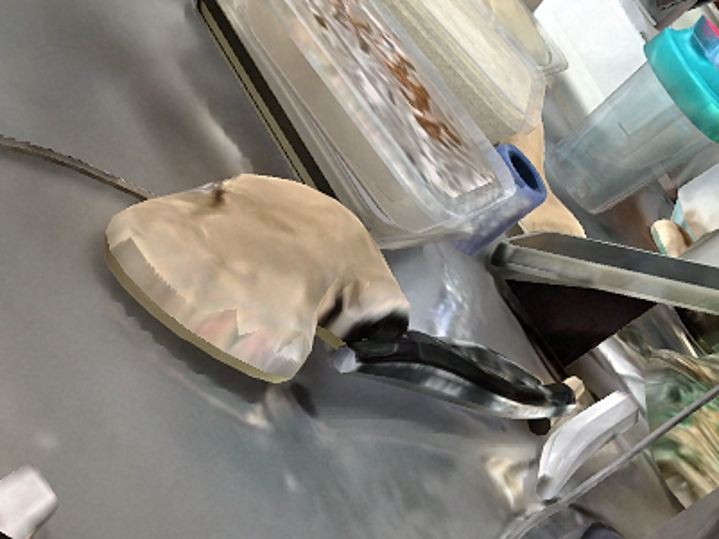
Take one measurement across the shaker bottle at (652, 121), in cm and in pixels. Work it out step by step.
Actual size ≈ 7.5 cm
Edges: (622, 83), (684, 161)
Size in pixels = √((684 − 622)² + (161 − 83)²) = 100 px
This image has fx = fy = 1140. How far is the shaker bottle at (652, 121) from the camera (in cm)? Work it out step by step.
Depth = focal length × actual size ÷ size in pixels = 1140 × 7.5 ÷ 100 = 85.5 cm
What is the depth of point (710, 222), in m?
0.977
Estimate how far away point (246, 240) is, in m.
0.411
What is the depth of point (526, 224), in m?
0.709
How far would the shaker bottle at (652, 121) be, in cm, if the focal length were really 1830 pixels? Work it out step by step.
Depth = focal length × actual size ÷ size in pixels = 1830 × 7.5 ÷ 100 = 137.2 cm
